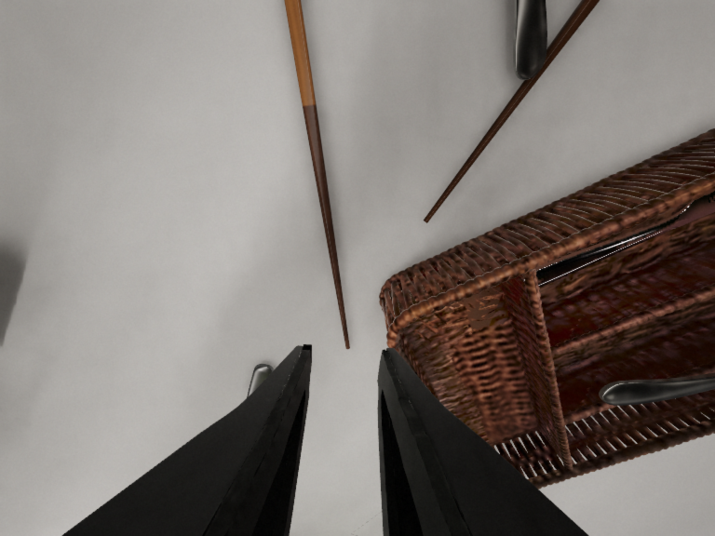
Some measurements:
How far back from the lens is the wooden chopstick at (299, 51)? roughly 13.2 cm
what is distance of the spot at pixel (704, 394) to the camera roughly 24.7 cm
The spot at pixel (605, 372) or the spot at pixel (695, 230): which one is nearer the camera? the spot at pixel (695, 230)
Need the farther of the spot at pixel (506, 230) and the spot at pixel (562, 531) from the camera. the spot at pixel (506, 230)
Between the wooden chopstick at (299, 51) and the spot at pixel (695, 230), how far is it? roughly 29.0 cm
